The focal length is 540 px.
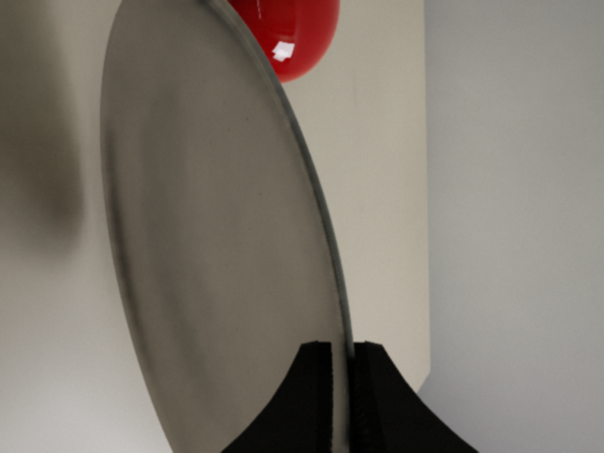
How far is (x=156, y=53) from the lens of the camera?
7.93 inches

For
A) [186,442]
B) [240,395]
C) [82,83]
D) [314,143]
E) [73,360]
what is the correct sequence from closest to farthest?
[240,395] < [186,442] < [82,83] < [73,360] < [314,143]

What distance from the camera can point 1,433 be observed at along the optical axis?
0.261 meters

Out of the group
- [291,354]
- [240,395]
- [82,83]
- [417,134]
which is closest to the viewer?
[291,354]

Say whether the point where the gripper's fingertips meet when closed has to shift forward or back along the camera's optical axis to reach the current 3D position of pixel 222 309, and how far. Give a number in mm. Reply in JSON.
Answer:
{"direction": "forward", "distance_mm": 78}

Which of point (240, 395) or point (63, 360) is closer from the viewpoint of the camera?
point (240, 395)

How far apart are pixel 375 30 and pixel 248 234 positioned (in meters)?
0.371

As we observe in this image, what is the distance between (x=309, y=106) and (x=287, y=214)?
11.41 inches

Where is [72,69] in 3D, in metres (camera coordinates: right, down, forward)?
(-0.110, -0.075, 0.257)

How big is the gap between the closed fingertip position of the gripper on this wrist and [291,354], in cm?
3.9

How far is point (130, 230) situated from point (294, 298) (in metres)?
0.145

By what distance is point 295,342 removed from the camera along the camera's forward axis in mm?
157

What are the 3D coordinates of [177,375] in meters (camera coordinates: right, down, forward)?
(-0.059, 0.070, 0.255)

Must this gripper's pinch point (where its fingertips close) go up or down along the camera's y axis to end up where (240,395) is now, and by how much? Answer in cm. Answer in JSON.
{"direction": "down", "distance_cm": 2.9}

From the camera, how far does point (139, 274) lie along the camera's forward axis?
27.2 cm

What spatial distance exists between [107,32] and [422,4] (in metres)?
0.386

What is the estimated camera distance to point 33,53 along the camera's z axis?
0.241 metres

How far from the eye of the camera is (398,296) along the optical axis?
644mm

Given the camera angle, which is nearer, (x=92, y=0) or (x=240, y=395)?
(x=240, y=395)

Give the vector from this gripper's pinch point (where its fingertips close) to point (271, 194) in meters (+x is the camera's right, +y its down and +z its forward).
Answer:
(-0.018, -0.044, 0.030)

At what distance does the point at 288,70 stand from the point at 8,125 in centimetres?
14.3

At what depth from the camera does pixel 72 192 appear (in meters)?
0.269

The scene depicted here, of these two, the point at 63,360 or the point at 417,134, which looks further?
the point at 417,134

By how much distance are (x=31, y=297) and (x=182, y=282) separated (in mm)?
83

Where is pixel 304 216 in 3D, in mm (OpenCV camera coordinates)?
(1, -3, 139)

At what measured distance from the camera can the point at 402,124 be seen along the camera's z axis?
0.567 metres

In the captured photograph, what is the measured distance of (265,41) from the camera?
0.916 ft
